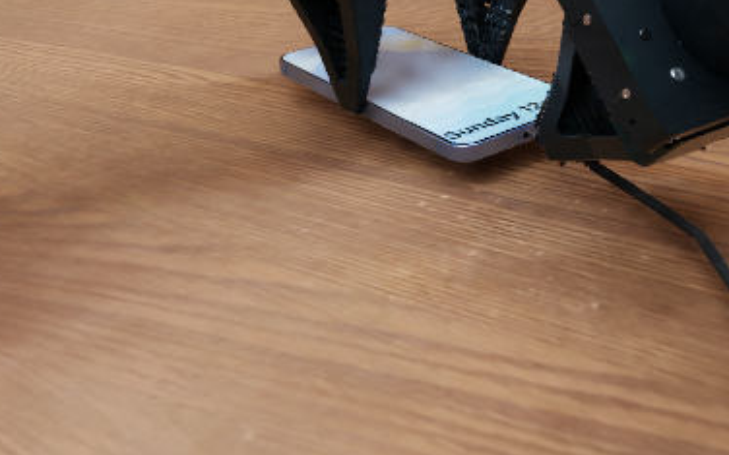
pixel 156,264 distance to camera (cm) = 37.9
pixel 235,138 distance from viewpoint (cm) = 48.5
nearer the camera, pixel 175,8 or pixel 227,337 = pixel 227,337
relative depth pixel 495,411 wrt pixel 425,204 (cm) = -12.0
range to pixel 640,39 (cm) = 30.2
